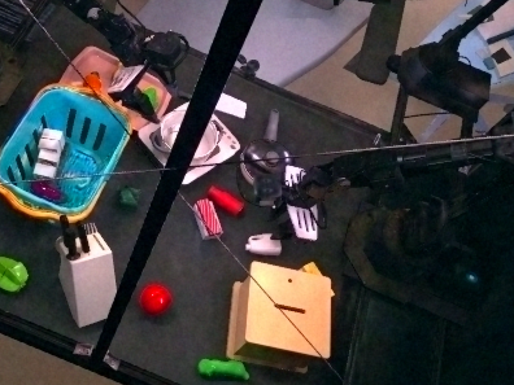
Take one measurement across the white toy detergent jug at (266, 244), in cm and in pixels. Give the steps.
True size ≈ 6.5 cm
Opposite edges: (246, 244), (280, 244)
Size in the image = 280 - 246 = 34 px
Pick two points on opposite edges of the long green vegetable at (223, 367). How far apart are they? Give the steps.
True size ≈ 8.2 cm
Opposite edges: (198, 365), (245, 370)
Size in the image = sqrt((245 - 198)^2 + (370 - 365)^2) = 47 px
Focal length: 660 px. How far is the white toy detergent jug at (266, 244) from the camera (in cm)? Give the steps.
Depth = focal length * true size / size in the image = 660 * 6.5 / 34 = 126.2 cm
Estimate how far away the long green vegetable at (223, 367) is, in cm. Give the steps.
Depth = focal length * true size / size in the image = 660 * 8.2 / 47 = 115.1 cm
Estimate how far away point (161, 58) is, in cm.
108.8
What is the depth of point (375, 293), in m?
1.317
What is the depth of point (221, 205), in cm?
132.1
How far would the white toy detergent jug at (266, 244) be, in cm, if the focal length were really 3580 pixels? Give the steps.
Depth = focal length * true size / size in the image = 3580 * 6.5 / 34 = 684.4 cm
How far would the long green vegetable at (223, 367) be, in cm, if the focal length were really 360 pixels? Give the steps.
Depth = focal length * true size / size in the image = 360 * 8.2 / 47 = 62.8 cm
